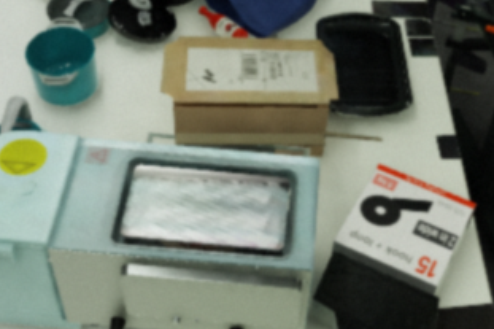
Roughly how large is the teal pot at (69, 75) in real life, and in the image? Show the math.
Physical size ≈ 14.7 cm
Edge pixels: (50, 21), (76, 104)
Size in pixels = √((76 - 50)² + (104 - 21)²) = 87 px
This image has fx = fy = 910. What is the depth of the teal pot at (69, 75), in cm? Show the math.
Distance = focal length · physical size / size in pixels = 910 · 14.7 / 87 = 153.8 cm
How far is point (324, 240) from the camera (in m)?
1.355
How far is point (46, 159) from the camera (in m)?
1.156
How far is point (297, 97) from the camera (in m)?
1.373
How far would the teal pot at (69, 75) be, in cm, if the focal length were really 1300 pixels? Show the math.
Distance = focal length · physical size / size in pixels = 1300 · 14.7 / 87 = 219.7 cm
